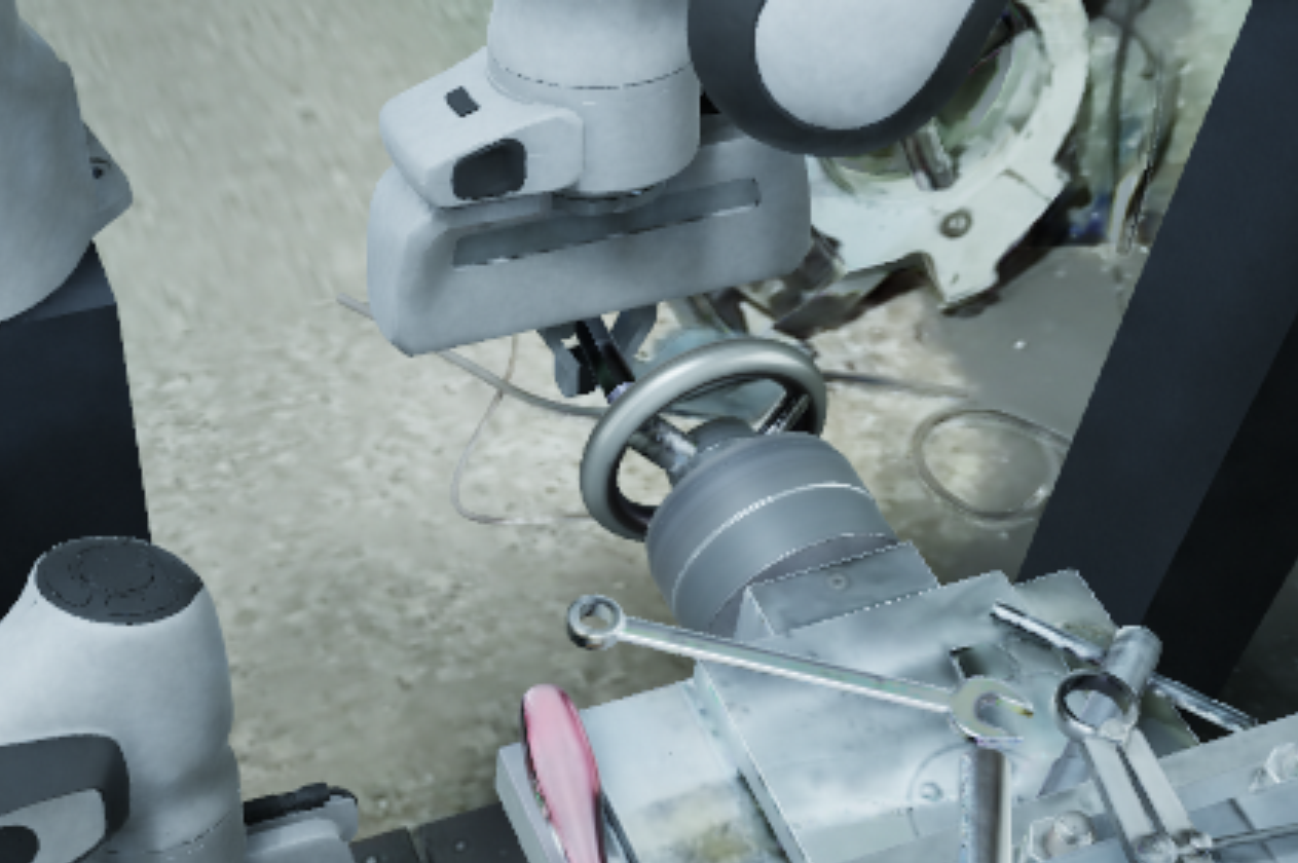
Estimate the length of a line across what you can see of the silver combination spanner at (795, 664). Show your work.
True size: about 16.4 cm
Opposite edges: (567, 608), (980, 711)
Size in the image = sqrt((980 - 567)^2 + (711 - 608)^2) = 426 px
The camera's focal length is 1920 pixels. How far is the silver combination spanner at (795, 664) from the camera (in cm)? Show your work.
Distance from the camera = focal length * true size / size in the image = 1920 * 16.4 / 426 = 73.9 cm
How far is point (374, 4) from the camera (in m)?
2.534
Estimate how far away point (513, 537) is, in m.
1.978
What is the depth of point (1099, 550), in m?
1.546
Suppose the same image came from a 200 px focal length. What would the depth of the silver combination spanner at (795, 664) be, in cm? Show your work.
Distance from the camera = focal length * true size / size in the image = 200 * 16.4 / 426 = 7.7 cm
